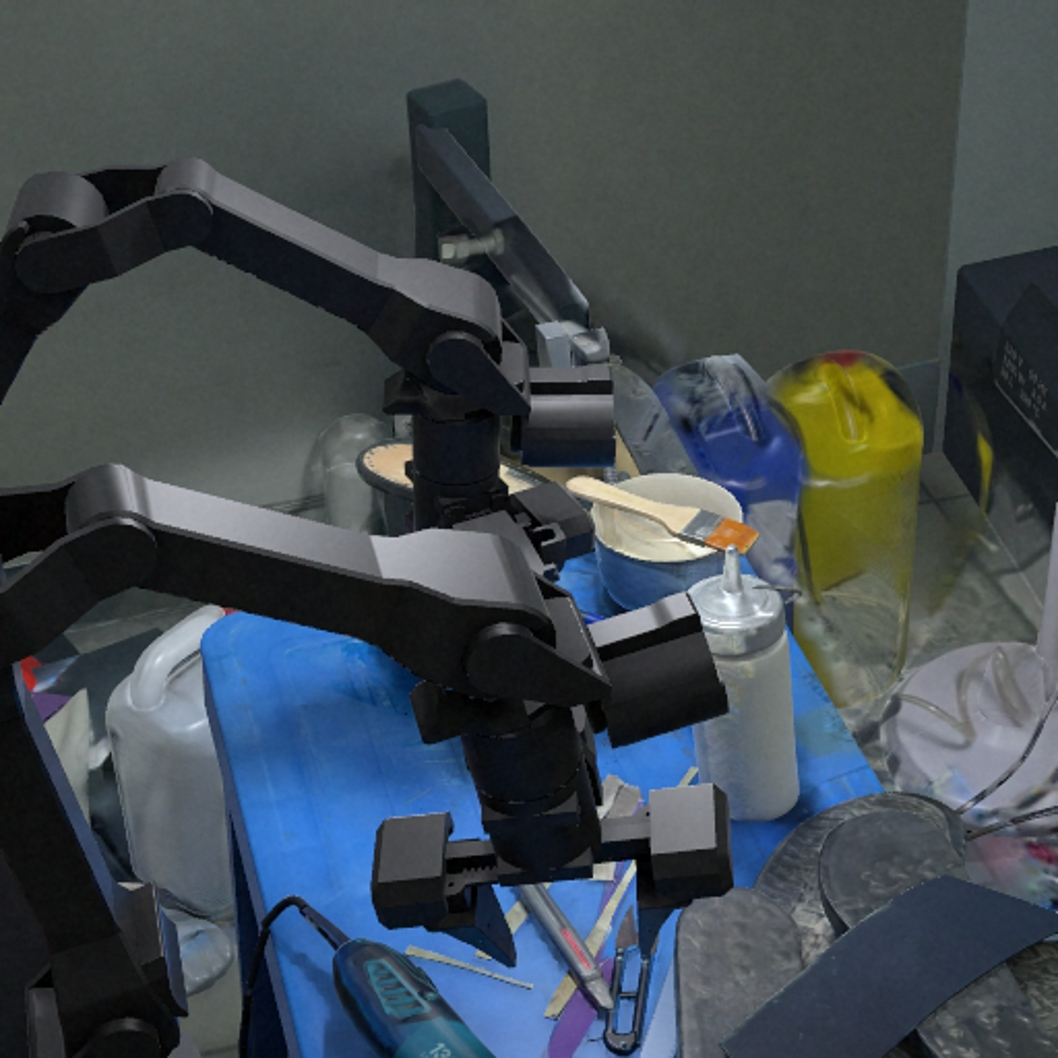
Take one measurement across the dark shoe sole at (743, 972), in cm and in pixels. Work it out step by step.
Physical size ≈ 7.3 cm
Edges: (673, 972), (801, 972)
Apparent size = 801 - 673 = 128 px
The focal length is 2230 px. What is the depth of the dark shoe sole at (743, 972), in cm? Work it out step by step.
Distance = focal length × physical size / apparent size = 2230 × 7.3 / 128 = 127.2 cm
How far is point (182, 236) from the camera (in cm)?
132.5
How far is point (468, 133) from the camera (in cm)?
201.4
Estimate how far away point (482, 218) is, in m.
1.874
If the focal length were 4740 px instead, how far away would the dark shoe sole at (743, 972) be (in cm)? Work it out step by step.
Distance = focal length × physical size / apparent size = 4740 × 7.3 / 128 = 270.3 cm
